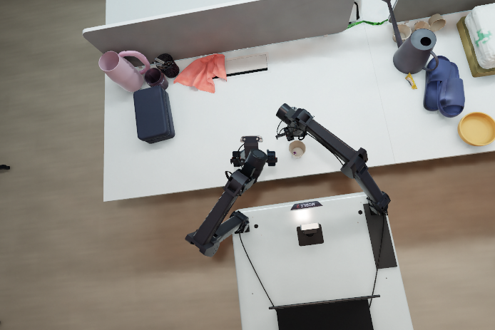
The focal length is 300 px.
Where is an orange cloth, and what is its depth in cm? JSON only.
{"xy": [201, 73], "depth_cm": 152.6}
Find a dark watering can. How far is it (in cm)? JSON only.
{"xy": [411, 53], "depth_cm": 130.5}
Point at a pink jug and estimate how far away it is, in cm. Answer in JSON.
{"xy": [117, 71], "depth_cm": 139.1}
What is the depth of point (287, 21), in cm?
136.2
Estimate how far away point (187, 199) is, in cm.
217.9
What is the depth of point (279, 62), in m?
1.519
